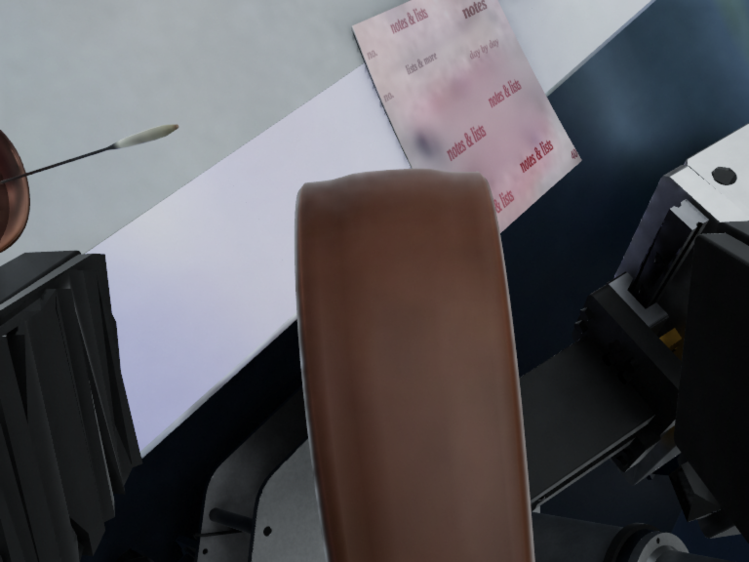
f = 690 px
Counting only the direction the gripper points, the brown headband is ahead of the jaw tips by 0.9 cm.
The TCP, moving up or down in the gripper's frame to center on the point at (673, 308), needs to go 3.1 cm down.
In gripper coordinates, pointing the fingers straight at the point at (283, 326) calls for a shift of 6.8 cm to the left and 14.7 cm down.
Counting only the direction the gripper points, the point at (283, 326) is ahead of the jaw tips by 35.8 cm.
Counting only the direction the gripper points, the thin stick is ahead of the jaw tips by 15.9 cm.
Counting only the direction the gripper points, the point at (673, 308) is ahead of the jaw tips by 9.6 cm.
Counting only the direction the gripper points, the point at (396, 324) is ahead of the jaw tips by 0.7 cm.
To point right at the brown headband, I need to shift 0.2 cm to the right and 0.2 cm up.
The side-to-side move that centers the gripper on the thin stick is 8.7 cm to the left.
